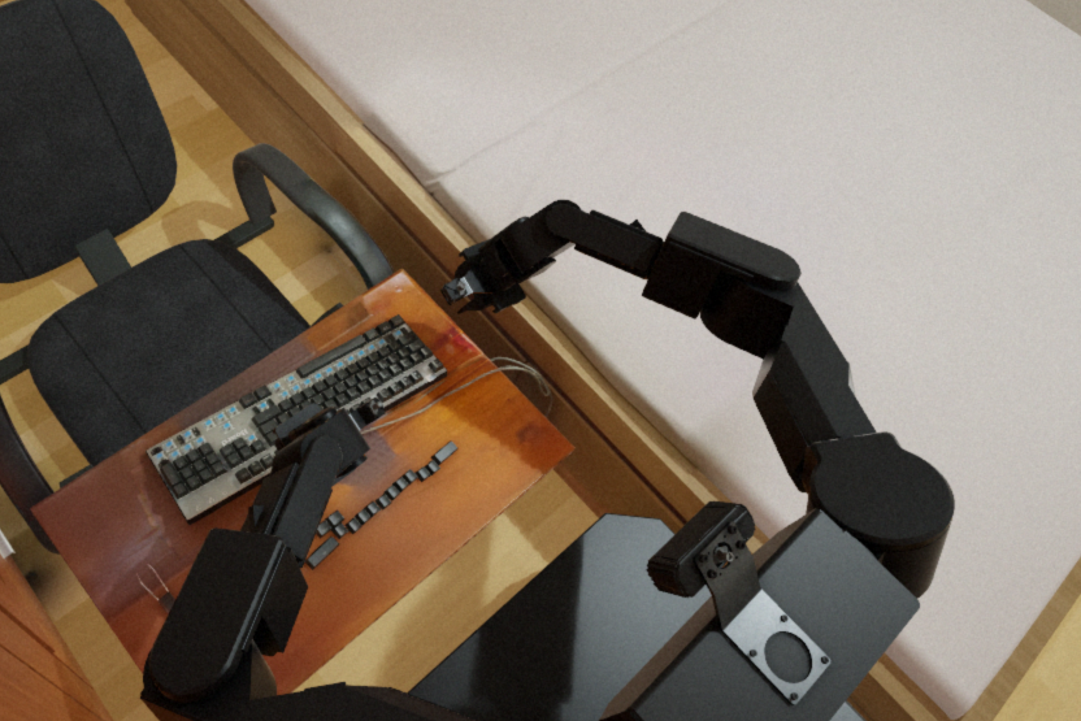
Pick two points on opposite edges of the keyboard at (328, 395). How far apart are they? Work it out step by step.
Physical size ≈ 43.4 cm
Opposite edges: (167, 488), (423, 342)
Apparent size = √((423 − 167)² + (488 − 342)²) = 295 px
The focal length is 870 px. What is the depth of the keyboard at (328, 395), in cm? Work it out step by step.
Distance from the camera = focal length × physical size ÷ apparent size = 870 × 43.4 ÷ 295 = 128.0 cm
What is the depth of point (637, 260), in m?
1.111
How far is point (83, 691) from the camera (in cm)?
106.4
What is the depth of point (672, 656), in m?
0.711
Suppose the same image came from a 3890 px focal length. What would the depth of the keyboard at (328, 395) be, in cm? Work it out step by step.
Distance from the camera = focal length × physical size ÷ apparent size = 3890 × 43.4 ÷ 295 = 572.3 cm
